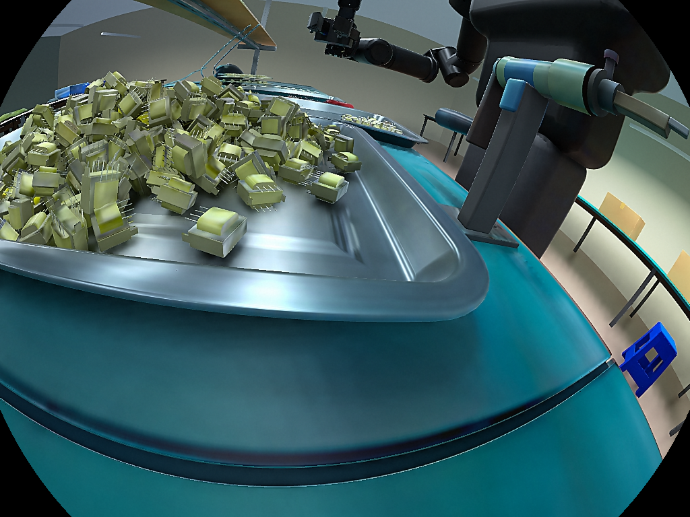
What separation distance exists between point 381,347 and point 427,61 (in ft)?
2.539

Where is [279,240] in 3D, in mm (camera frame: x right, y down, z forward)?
(-26, -7, 101)

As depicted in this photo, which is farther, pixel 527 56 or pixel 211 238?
pixel 527 56

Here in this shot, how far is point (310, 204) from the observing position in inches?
5.10

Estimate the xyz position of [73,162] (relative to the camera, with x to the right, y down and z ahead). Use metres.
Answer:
(-0.130, -0.046, 0.069)

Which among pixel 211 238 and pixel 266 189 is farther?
pixel 266 189

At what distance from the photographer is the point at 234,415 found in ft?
0.157

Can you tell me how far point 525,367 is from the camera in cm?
7.6

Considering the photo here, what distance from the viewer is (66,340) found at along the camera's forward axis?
4.1cm

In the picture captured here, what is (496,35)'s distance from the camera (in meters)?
0.247

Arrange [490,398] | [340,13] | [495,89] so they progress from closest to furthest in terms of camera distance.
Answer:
[490,398] → [495,89] → [340,13]

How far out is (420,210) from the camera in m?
0.116

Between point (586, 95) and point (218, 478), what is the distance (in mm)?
184

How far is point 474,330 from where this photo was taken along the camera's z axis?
0.087 meters

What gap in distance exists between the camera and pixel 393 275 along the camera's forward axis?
0.101 m

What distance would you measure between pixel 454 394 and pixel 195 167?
0.130 m

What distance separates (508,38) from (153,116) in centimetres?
44.4
